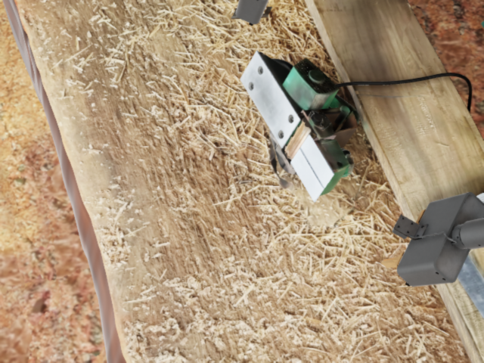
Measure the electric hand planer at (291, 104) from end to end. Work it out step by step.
True size ≈ 28.7 cm
Endpoints: (252, 56), (348, 175)
Size in pixels = √((348 − 252)² + (175 − 56)²) = 153 px
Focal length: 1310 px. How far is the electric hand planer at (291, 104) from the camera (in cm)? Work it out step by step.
Depth = focal length × true size ÷ size in pixels = 1310 × 28.7 ÷ 153 = 245.7 cm
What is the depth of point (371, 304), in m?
2.28
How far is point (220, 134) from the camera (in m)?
2.48
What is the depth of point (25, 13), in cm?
264.9
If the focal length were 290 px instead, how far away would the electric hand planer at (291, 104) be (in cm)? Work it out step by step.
Depth = focal length × true size ÷ size in pixels = 290 × 28.7 ÷ 153 = 54.4 cm
